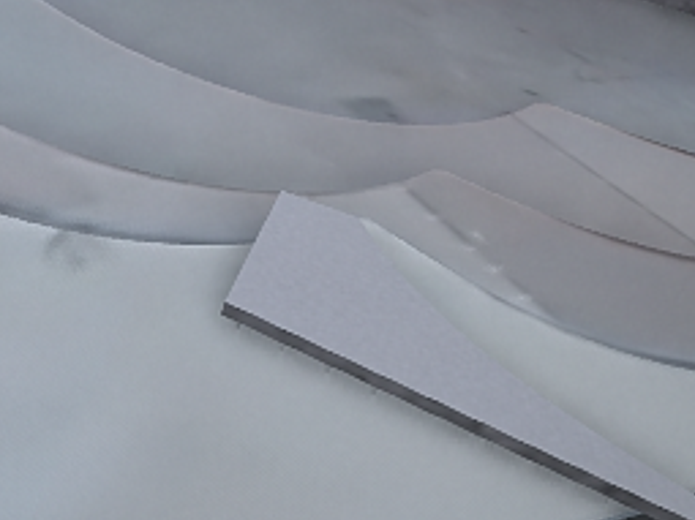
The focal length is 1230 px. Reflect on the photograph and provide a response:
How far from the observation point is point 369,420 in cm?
37.8

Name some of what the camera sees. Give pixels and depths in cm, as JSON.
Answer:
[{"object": "flat whitish panel", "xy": [61, 483], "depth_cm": 32.5}, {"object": "light grey tapering offcut", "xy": [344, 311], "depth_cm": 39.9}]

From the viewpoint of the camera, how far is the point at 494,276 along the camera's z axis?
0.465m

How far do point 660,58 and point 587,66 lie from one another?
72 mm

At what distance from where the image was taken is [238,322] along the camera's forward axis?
39.0 centimetres

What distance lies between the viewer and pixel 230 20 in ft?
2.104

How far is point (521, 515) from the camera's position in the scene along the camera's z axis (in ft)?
1.218

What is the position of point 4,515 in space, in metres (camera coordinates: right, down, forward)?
(-0.089, 0.067, 0.312)

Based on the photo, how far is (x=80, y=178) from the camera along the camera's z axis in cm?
43.0

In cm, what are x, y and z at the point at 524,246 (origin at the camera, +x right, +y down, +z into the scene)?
(6.9, -0.5, 49.0)

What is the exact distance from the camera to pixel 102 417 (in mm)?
345

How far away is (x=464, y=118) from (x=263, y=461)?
31.2cm

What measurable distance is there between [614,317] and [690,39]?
41.2 centimetres

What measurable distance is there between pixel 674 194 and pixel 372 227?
21.0 cm

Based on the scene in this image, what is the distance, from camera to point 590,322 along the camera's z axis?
461 mm
